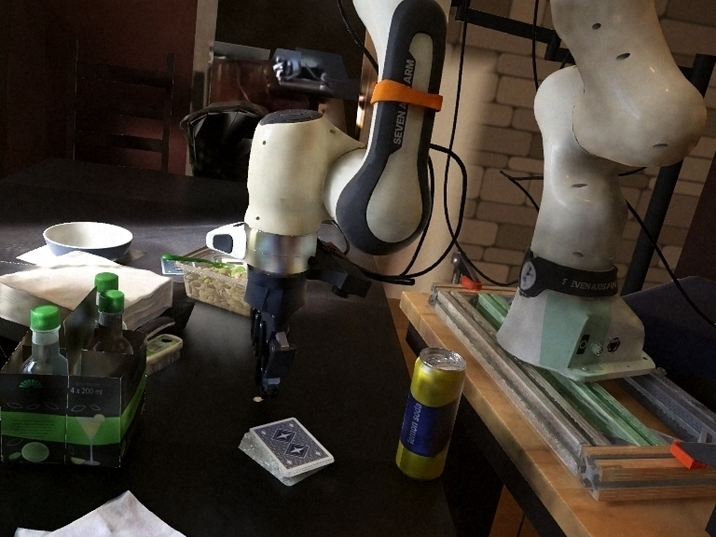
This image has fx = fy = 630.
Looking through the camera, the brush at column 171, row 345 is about 87.2 cm away.
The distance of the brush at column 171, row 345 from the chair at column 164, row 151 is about 189.3 cm.
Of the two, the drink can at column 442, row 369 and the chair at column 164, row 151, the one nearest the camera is the drink can.
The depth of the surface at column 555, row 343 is 82.9 cm.
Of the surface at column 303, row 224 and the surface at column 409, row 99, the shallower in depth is the surface at column 409, row 99.
